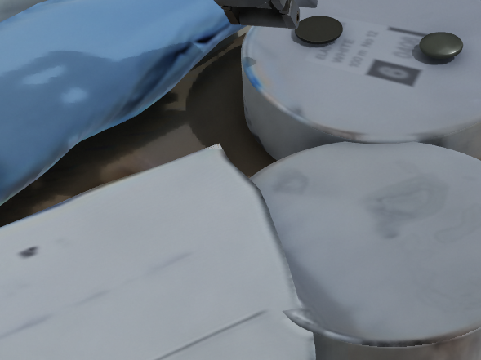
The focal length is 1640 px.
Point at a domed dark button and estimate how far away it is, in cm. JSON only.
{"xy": [433, 47], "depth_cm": 85.2}
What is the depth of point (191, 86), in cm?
92.1
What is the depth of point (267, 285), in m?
0.724
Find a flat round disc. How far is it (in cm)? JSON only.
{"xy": [311, 33], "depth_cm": 87.9}
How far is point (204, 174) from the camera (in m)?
0.786
